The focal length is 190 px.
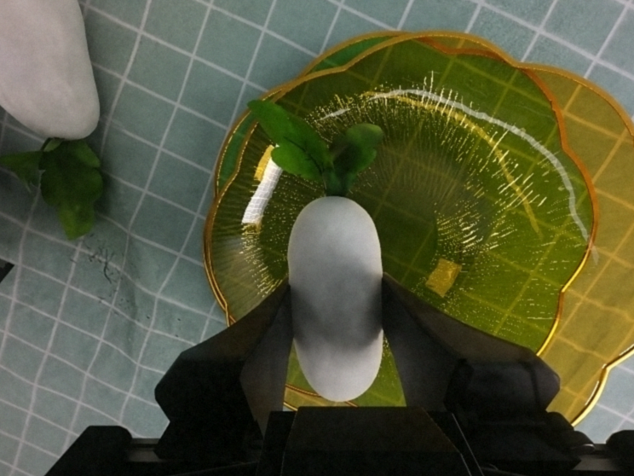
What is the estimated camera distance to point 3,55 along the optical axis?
11.9 centimetres

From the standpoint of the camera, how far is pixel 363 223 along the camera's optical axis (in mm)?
94

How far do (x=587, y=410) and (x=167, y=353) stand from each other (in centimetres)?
30.0

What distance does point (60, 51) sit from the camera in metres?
0.13

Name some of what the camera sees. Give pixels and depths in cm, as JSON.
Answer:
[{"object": "white radish", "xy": [350, 267], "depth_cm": 8.7}, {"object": "green plate", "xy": [222, 168], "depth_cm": 12.7}]

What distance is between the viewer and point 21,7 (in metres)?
0.12

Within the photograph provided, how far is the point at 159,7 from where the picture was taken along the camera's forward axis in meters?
0.16

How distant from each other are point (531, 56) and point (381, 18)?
11.6 centimetres

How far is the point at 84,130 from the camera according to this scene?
0.15 meters

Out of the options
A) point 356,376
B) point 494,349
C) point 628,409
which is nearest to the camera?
point 494,349

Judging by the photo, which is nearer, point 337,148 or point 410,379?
point 410,379

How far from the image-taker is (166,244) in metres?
0.17

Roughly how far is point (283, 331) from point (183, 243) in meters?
0.14

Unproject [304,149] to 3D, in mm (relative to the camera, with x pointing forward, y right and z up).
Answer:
(116, -7, 53)

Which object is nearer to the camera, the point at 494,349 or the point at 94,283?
the point at 494,349

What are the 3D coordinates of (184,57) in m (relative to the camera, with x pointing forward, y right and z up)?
(0.158, -0.107, 0.146)

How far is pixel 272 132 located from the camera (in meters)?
0.11

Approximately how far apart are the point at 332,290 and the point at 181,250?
155 mm
